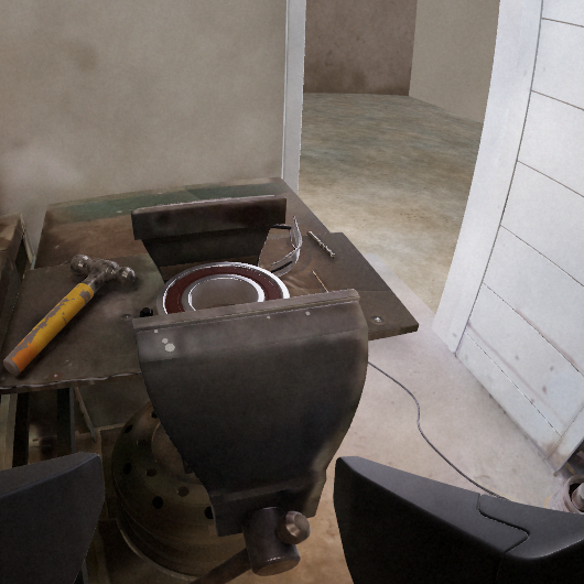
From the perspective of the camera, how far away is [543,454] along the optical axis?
1.38m

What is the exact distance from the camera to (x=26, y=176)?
0.86 metres

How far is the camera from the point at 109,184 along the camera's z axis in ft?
3.16

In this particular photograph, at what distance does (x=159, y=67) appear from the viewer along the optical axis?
33.72 inches

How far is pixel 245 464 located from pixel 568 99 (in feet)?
4.58

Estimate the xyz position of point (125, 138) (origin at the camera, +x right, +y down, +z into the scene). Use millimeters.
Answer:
(-383, -362, 917)

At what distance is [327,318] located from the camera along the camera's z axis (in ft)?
0.78

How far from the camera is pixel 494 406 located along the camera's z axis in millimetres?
1612

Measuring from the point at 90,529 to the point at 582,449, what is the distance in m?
1.77

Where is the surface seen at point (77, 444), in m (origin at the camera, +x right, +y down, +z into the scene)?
(-0.738, 0.539, 1.321)

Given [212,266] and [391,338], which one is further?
[391,338]

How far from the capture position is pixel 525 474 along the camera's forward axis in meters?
1.34

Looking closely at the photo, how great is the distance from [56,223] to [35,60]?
1.248 feet

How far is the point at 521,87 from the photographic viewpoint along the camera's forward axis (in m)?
1.21

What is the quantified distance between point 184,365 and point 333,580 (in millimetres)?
1146

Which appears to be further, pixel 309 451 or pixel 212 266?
pixel 212 266

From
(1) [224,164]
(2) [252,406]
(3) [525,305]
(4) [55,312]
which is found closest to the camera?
(2) [252,406]
